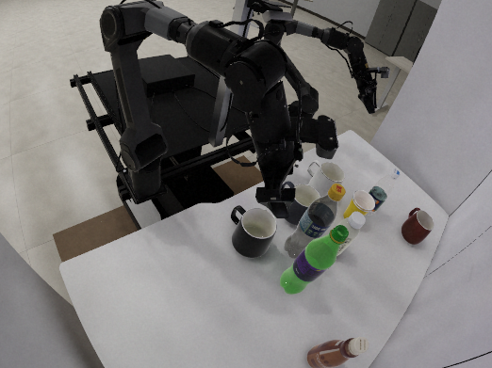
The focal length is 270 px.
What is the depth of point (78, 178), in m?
1.459
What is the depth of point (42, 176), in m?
1.390
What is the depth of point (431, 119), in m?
0.870
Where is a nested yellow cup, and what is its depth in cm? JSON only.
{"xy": [365, 201], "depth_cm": 72.5}
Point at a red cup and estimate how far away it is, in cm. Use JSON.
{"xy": [415, 222], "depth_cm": 67.9}
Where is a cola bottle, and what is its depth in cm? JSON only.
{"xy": [325, 209], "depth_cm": 49.1}
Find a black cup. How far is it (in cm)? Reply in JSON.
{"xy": [257, 221], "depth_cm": 64.0}
